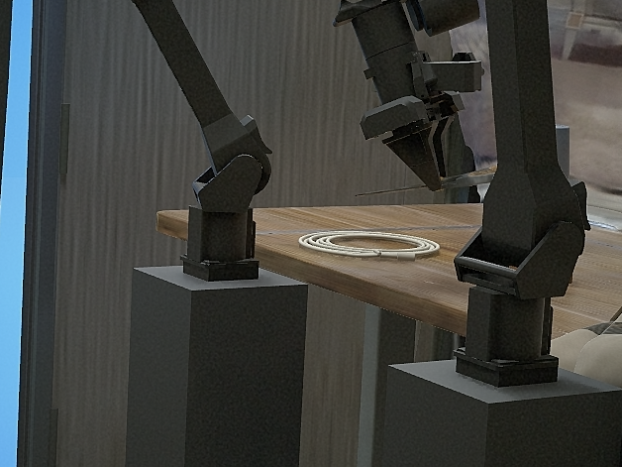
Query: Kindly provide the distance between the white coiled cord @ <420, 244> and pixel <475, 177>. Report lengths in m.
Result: 0.32 metres
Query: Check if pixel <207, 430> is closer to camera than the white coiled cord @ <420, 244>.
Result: Yes
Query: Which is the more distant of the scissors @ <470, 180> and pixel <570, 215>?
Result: The scissors @ <470, 180>
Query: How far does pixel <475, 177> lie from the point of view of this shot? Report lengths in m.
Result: 1.80 metres
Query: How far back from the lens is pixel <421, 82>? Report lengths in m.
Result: 1.80 metres
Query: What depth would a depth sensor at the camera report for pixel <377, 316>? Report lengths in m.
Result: 2.51 metres
